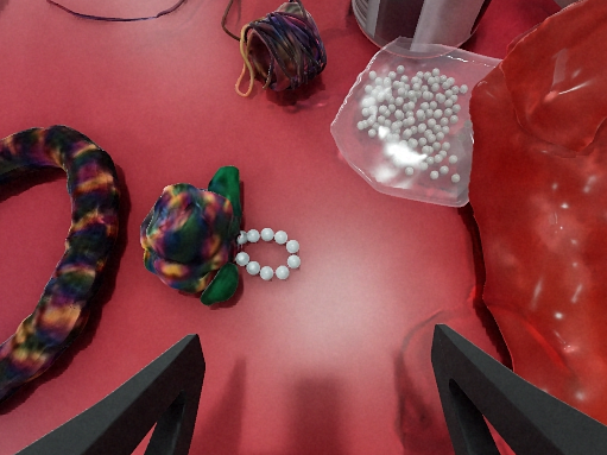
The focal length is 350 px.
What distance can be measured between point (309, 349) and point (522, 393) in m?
0.12

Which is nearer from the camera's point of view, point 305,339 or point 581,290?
point 581,290

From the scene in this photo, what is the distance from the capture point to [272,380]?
171 millimetres

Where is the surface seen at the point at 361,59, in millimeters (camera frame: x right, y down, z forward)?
(39, -109, 224)

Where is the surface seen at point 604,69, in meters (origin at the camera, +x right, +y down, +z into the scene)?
(0.101, -0.053, 0.109)

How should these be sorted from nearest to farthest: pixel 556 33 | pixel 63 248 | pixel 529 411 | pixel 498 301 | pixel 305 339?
pixel 529 411, pixel 556 33, pixel 498 301, pixel 305 339, pixel 63 248

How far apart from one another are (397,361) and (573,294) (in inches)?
3.20

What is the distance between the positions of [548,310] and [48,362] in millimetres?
217

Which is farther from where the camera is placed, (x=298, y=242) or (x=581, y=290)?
(x=298, y=242)

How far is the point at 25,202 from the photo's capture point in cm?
20.8

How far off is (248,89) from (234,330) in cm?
13.9

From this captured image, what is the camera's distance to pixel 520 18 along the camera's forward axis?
0.745ft

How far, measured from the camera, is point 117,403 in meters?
0.07

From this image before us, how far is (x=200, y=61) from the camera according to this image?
0.23 meters

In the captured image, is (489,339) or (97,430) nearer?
(97,430)

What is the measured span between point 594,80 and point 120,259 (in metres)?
0.22

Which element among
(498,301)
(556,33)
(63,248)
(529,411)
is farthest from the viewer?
(63,248)

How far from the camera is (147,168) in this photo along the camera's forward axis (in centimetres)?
21.0

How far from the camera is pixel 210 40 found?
0.23 m

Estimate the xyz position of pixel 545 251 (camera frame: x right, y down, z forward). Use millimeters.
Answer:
(101, 10, 139)

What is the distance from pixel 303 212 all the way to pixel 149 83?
0.13 m

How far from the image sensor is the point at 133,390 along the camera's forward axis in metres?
0.08

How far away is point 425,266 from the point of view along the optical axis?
18.2 cm
